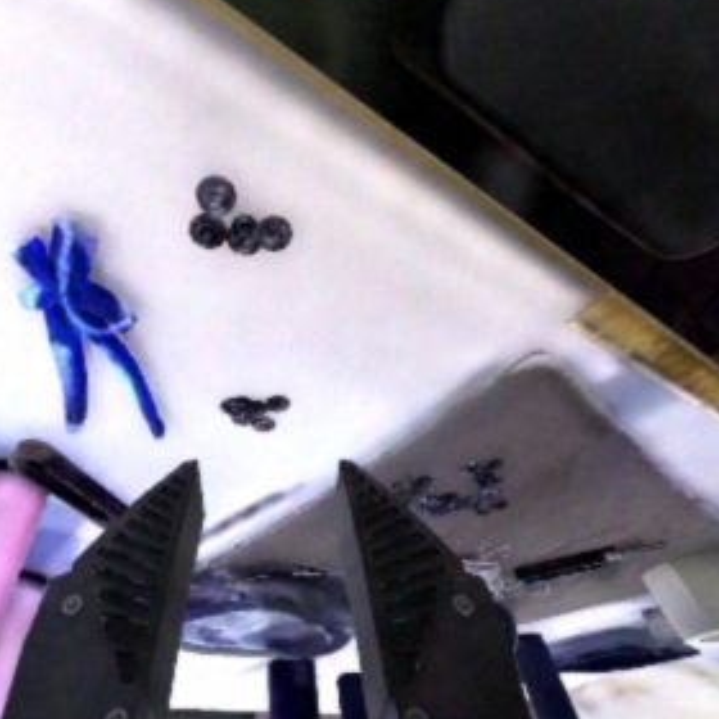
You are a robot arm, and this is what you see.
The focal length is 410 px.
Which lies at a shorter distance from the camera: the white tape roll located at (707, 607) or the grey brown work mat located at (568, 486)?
The grey brown work mat
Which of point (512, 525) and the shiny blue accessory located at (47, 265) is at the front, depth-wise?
The shiny blue accessory located at (47, 265)
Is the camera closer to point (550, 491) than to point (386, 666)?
No
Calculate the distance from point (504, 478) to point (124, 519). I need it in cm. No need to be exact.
About 19 centimeters
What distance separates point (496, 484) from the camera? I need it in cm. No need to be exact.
About 23 centimeters
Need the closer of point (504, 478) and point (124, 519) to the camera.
Point (124, 519)
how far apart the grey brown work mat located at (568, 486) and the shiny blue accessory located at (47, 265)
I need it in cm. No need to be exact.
About 26 centimeters
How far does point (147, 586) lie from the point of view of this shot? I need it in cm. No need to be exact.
About 9 centimeters
